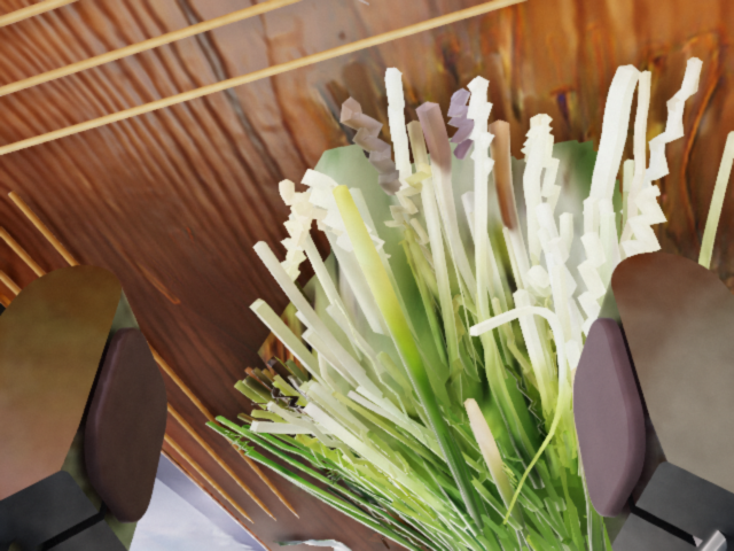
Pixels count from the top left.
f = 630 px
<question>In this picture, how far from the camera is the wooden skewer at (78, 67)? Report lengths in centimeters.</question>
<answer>The camera is 16.6 cm from the wooden skewer at (78, 67).</answer>
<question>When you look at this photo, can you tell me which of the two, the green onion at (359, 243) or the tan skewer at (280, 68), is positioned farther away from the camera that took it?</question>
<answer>Farther: the tan skewer</answer>
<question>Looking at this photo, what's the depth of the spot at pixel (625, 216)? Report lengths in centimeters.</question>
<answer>18.7 cm, roughly.</answer>
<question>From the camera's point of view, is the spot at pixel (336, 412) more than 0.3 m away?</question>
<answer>no</answer>
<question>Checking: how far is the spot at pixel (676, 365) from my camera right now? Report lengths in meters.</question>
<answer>Estimated at 0.104 m.</answer>
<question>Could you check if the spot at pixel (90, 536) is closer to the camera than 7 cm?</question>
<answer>no</answer>
